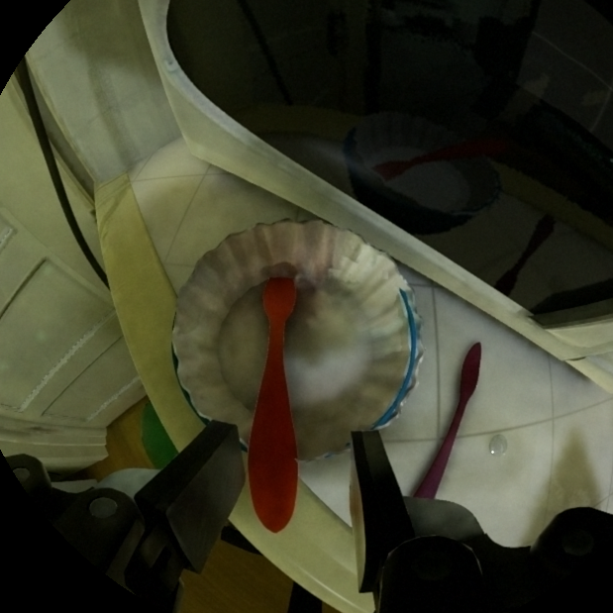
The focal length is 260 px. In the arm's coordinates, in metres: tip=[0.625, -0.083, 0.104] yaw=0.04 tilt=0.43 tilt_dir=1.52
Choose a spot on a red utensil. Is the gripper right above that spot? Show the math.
Red utensil: pixel (280, 495)
Going straight down, the gripper lands at: (309, 431)
Error right in the image ≈ -0.009 m
Error up in the image ≈ -0.025 m
Image right, in the arm's axes = (cos(yaw), sin(yaw)) = (cos(0.04), sin(0.04)) = (0.999, 0.040)
Image up, in the arm's axes = (-sin(yaw), cos(yaw)) = (-0.040, 0.999)
Move = error right · image right + error up · image up = -0.009 · (0.999, 0.040) + (-0.025) · (-0.040, 0.999) = (-0.008, -0.025) m
New position = tip + move = (0.625, -0.083) + (-0.008, -0.025) = (0.617, -0.108) m
Distance to move = √((-0.008)² + (-0.025)²) = 0.026 m
Lined up (within 0.02 m)? 0.026 ≥ 0.02, so no
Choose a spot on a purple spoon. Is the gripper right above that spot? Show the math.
Purple spoon: pixel (433, 480)
Going straight down, the gripper lands at: (309, 431)
Error right in the image ≈ 0.072 m
Error up in the image ≈ -0.040 m
Image right, in the arm's axes = (cos(yaw), sin(yaw)) = (cos(0.04), sin(0.04)) = (0.999, 0.040)
Image up, in the arm's axes = (-sin(yaw), cos(yaw)) = (-0.040, 0.999)
Move = error right · image right + error up · image up = 0.072 · (0.999, 0.040) + (-0.040) · (-0.040, 0.999) = (0.074, -0.037) m
New position = tip + move = (0.625, -0.083) + (0.074, -0.037) = (0.699, -0.120) m
Distance to move = √(0.074² + (-0.037)²) = 0.083 m
Lined up (within 0.02 m)? 0.083 ≥ 0.02, so no
